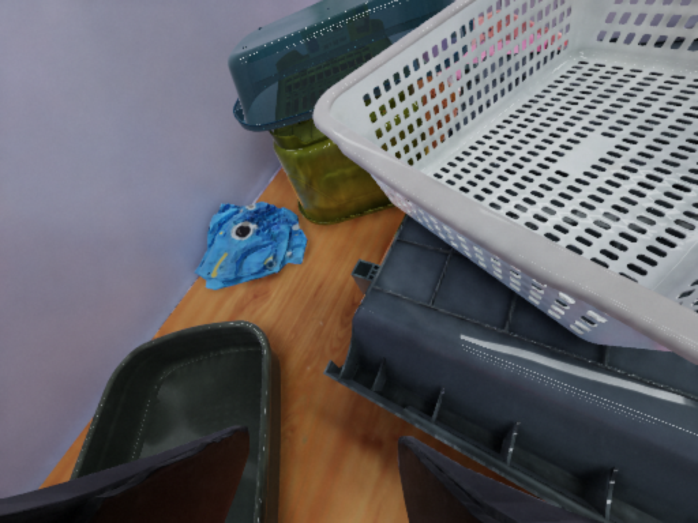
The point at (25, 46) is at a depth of 30.9 cm.
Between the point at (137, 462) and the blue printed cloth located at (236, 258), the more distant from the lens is the blue printed cloth located at (236, 258).
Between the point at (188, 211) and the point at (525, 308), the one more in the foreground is the point at (525, 308).
